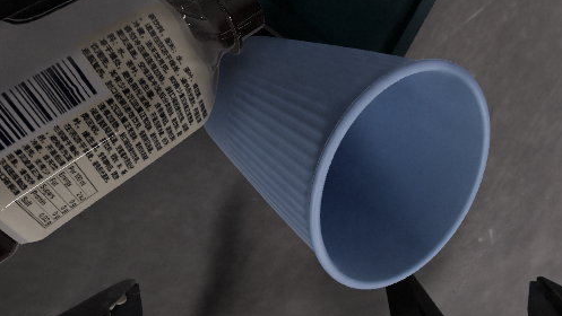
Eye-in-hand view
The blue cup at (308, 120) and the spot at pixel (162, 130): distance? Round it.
5 centimetres
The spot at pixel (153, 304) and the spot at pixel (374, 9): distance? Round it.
19 centimetres
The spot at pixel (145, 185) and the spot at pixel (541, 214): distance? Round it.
38 centimetres
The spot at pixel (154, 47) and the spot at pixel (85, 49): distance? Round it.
2 centimetres
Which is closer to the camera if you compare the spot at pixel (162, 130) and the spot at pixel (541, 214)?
the spot at pixel (162, 130)
